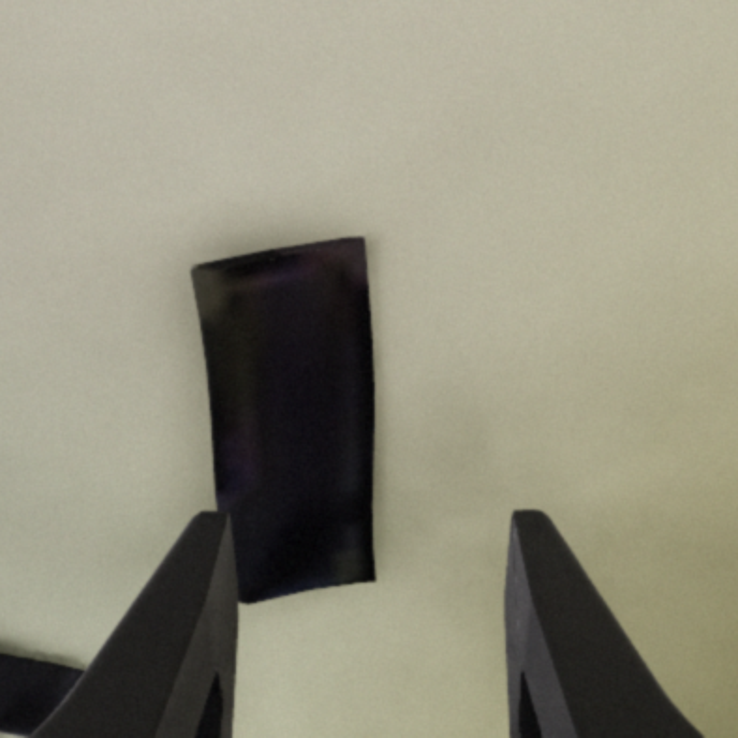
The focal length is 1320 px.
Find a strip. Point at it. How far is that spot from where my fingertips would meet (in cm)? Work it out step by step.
Where the fingertips would meet: pixel (371, 553), depth: about 12.9 cm
Strip: pixel (319, 401), depth: about 12.8 cm
Forward = object depth - fingertip depth = 12.8 - 12.9 = -0.1 cm
Right of the fingertips: about -0.5 cm
Down from the fingertips: about -1.5 cm
Straight-line distance = sqrt(forward^2 + right^2 + down^2) = sqrt((-0.1)^2 + (-0.5)^2 + (-1.5)^2) = 1.6 cm
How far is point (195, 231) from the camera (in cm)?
11.7
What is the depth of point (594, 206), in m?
0.115
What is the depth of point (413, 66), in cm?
10.7
